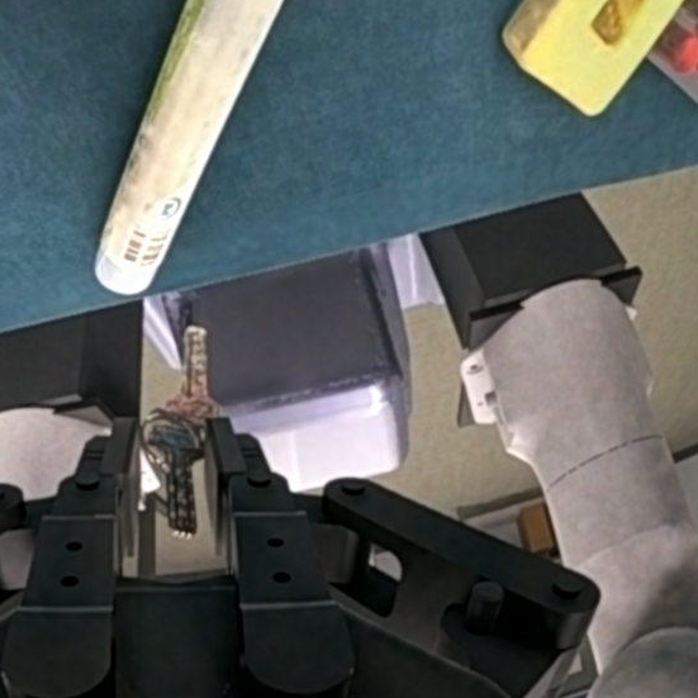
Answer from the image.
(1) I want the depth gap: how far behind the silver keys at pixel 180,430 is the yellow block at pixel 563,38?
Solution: 9.0 cm
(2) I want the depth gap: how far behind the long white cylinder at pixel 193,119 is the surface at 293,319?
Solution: 30.9 cm
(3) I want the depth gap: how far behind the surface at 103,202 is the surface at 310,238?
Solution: 6.3 cm
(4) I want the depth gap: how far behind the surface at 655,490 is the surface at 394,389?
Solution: 13.1 cm
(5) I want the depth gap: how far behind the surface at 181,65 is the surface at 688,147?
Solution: 15.2 cm
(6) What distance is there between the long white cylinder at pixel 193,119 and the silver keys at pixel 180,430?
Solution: 14.9 cm
